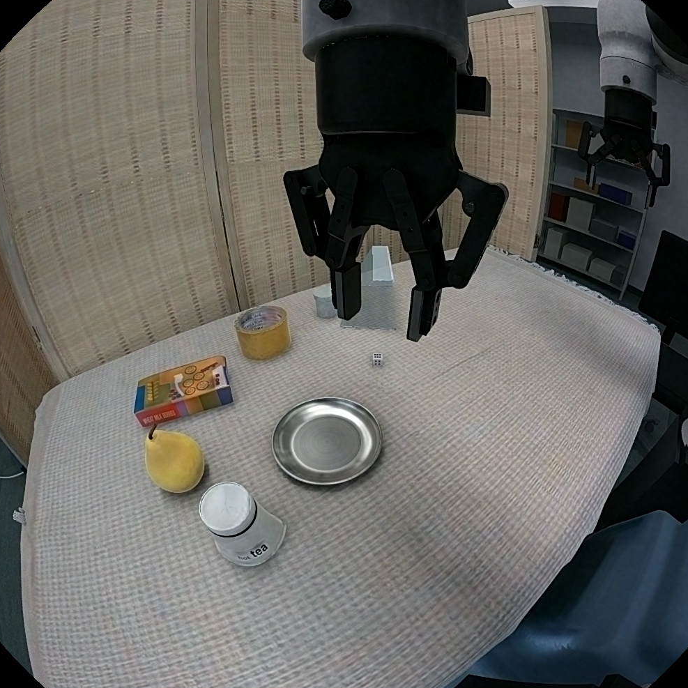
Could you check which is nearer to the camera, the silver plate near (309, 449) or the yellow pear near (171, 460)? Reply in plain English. The yellow pear, it seems.
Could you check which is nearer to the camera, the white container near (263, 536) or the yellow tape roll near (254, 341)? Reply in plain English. The white container, it seems.
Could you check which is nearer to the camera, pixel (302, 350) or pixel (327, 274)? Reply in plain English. Pixel (302, 350), it seems.
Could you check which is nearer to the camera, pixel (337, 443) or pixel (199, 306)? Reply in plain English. Pixel (337, 443), it seems.
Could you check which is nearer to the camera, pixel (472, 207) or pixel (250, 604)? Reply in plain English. Pixel (472, 207), it seems.
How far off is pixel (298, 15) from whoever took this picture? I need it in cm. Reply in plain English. It's roughly 46.1 centimetres from the lens.
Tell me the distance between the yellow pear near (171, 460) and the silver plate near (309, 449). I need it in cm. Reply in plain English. Somewhere around 16.7 centimetres.
